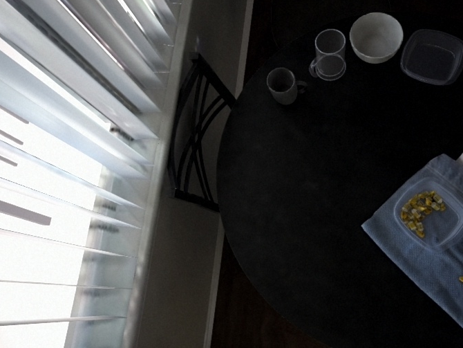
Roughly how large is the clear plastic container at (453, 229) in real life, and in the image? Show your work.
Real span ≈ 17.7 cm
Opposite edges: (409, 238), (455, 191)
Span in the image = √((455 − 409)² + (238 − 191)²) = 66 px
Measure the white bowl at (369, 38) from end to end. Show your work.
Real span ≈ 16.3 cm
Opposite edges: (353, 49), (400, 25)
Span in the image = √((400 − 353)² + (49 − 25)²) = 53 px
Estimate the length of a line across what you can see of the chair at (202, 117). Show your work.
Real span ≈ 44.8 cm
Opposite edges: (191, 203), (210, 67)
Span in the image = √((210 − 191)² + (203 − 67)²) = 137 px
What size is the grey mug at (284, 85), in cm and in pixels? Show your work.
Real span ≈ 11.3 cm
Opposite edges: (270, 71), (296, 97)
Span in the image = √((296 − 270)² + (97 − 71)²) = 37 px
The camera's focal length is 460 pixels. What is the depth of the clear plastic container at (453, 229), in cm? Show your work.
Depth = focal length × real span ÷ span in the image = 460 × 17.7 ÷ 66 = 123.4 cm
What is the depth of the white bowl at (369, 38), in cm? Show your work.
Depth = focal length × real span ÷ span in the image = 460 × 16.3 ÷ 53 = 141.5 cm
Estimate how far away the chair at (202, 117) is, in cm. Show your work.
Depth = focal length × real span ÷ span in the image = 460 × 44.8 ÷ 137 = 150.4 cm
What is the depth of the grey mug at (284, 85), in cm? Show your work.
Depth = focal length × real span ÷ span in the image = 460 × 11.3 ÷ 37 = 140.5 cm
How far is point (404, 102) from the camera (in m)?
1.397
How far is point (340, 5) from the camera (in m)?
1.877
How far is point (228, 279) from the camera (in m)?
2.047
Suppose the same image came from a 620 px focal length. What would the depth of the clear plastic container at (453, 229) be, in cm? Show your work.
Depth = focal length × real span ÷ span in the image = 620 × 17.7 ÷ 66 = 166.3 cm
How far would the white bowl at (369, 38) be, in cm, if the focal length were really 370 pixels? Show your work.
Depth = focal length × real span ÷ span in the image = 370 × 16.3 ÷ 53 = 113.8 cm
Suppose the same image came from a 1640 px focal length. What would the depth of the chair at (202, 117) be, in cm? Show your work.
Depth = focal length × real span ÷ span in the image = 1640 × 44.8 ÷ 137 = 536.3 cm
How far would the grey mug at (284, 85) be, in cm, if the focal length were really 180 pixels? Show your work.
Depth = focal length × real span ÷ span in the image = 180 × 11.3 ÷ 37 = 55.0 cm
